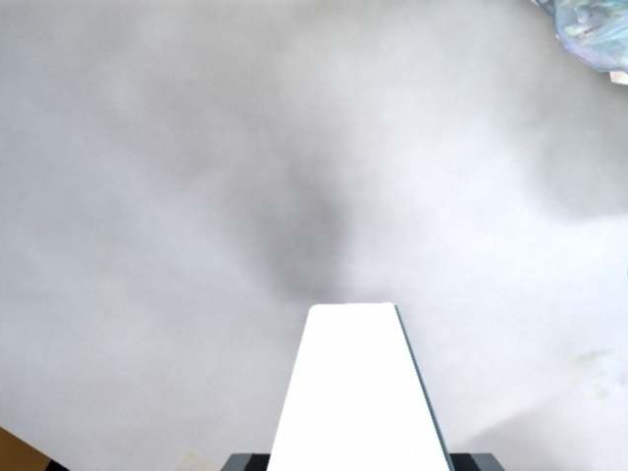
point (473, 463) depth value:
0.07 m
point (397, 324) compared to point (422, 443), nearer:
Point (422, 443)
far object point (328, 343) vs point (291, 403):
Point (328, 343)
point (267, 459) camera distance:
0.07 m
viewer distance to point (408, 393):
0.06 m
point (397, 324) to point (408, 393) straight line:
0.03 m
